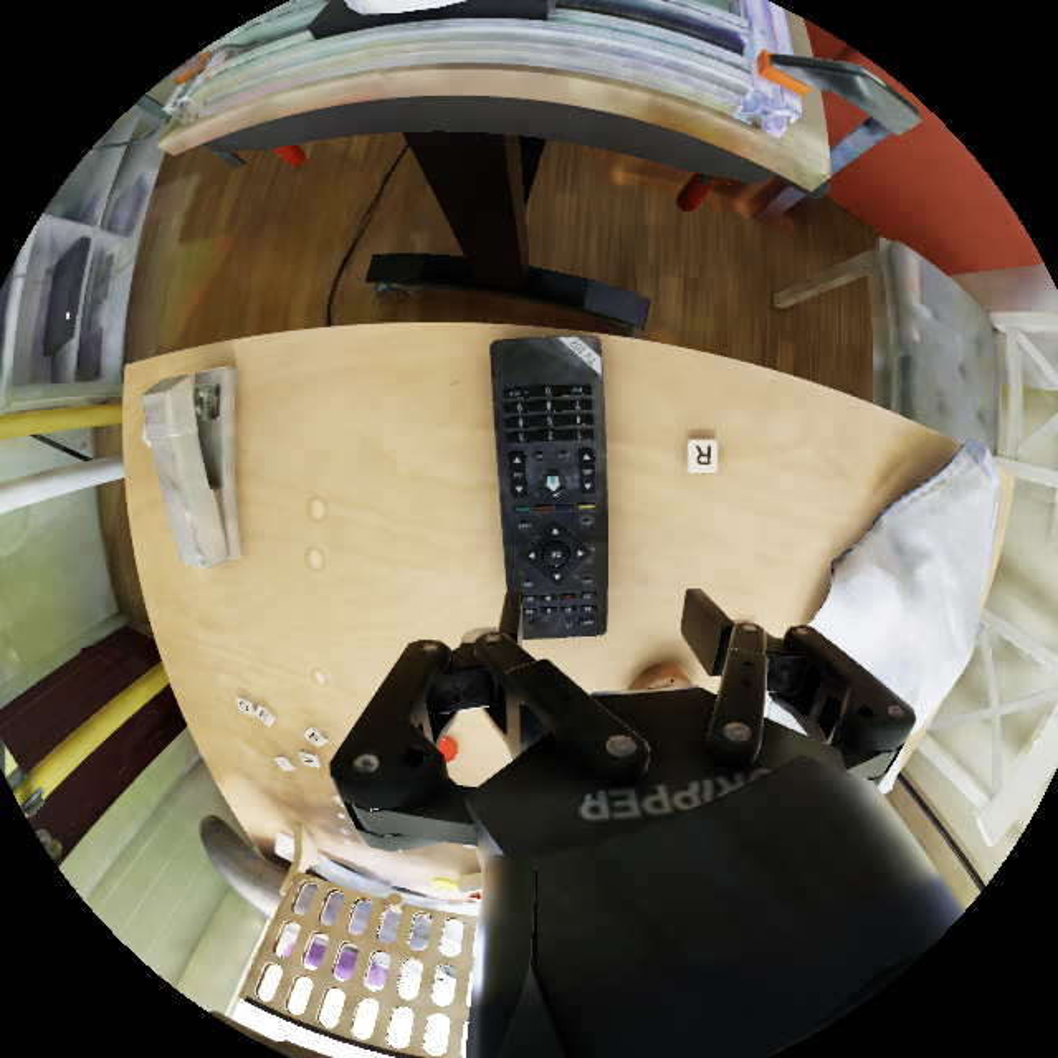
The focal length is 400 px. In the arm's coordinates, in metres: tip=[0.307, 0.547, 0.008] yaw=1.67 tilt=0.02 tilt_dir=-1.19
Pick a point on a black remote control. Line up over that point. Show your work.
Black remote control: pixel (534, 414)
Going straight down, the gripper lands at: (592, 573)
Error right in the picture ≈ -0.030 m
Error up in the picture ≈ 0.080 m
Picture right, in the arm's axes = (cos(yaw), sin(yaw)) = (cos(1.67), sin(1.67)) = (-0.099, 0.995)
Picture up, in the arm's axes = (-sin(yaw), cos(yaw)) = (-0.995, -0.099)
Move = error right * picture right + error up * picture up = -0.030 * (-0.099, 0.995) + 0.080 * (-0.995, -0.099) = (-0.077, -0.038) m
Target = tip + move = (0.307, 0.547) + (-0.077, -0.038) = (0.230, 0.509) m
Distance to move = sqrt((-0.077)^2 + (-0.038)^2) = 0.086 m
Lined up before moving (within 0.02 m)? 0.086 >= 0.02, so no
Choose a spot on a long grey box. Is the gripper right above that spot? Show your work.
Long grey box: pixel (205, 523)
Going straight down, the gripper lands at: (592, 573)
Error right in the picture ≈ -0.244 m
Error up in the picture ≈ 0.028 m
Picture right, in the arm's axes = (cos(yaw), sin(yaw)) = (cos(1.67), sin(1.67)) = (-0.099, 0.995)
Picture up, in the arm's axes = (-sin(yaw), cos(yaw)) = (-0.995, -0.099)
Move = error right * picture right + error up * picture up = -0.244 * (-0.099, 0.995) + 0.028 * (-0.995, -0.099) = (-0.004, -0.246) m
Target = tip + move = (0.307, 0.547) + (-0.004, -0.246) = (0.303, 0.301) m
Distance to move = sqrt((-0.004)^2 + (-0.246)^2) = 0.246 m
Lined up (within 0.02 m)? 0.246 >= 0.02, so no
